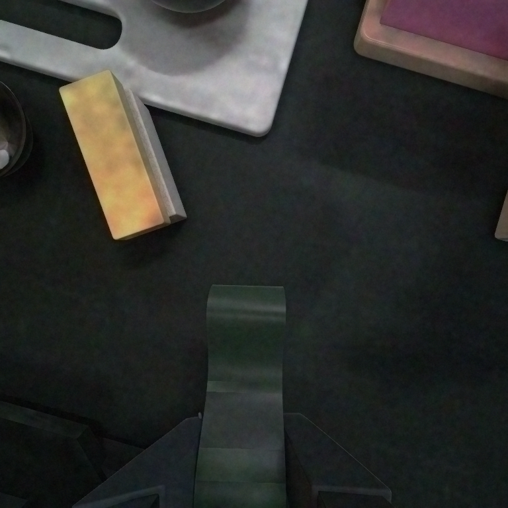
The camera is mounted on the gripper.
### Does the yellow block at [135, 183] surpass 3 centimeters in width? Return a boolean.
true

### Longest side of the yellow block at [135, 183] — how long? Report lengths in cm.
about 7.8 centimeters

